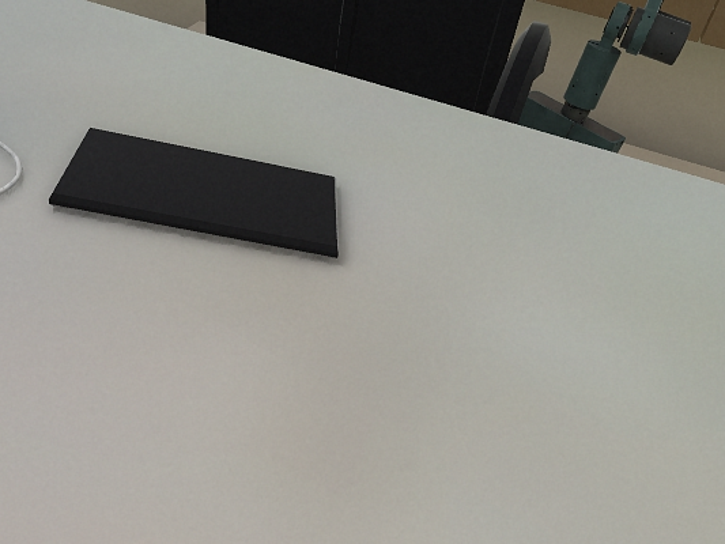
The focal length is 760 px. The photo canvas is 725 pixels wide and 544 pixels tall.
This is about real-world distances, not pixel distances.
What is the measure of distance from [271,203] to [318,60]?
2.370ft

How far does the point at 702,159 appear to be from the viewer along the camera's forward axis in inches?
87.64

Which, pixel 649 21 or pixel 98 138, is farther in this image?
pixel 649 21

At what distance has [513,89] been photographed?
746mm

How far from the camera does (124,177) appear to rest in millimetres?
435

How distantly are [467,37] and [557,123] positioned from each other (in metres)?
0.182

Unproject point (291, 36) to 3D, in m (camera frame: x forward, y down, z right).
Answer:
(1.100, -0.342, -0.103)

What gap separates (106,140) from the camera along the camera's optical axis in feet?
1.514

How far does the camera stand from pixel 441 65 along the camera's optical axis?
105.3 centimetres

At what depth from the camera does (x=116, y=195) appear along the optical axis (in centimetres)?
42.1

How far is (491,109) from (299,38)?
45.0cm

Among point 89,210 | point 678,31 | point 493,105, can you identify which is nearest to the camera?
point 89,210

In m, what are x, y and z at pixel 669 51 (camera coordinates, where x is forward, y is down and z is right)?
(0.985, -0.282, 0.391)

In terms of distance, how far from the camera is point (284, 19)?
1089mm

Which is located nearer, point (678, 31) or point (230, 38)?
point (678, 31)

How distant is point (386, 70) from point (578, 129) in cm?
28.0

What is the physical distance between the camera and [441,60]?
104.8 cm
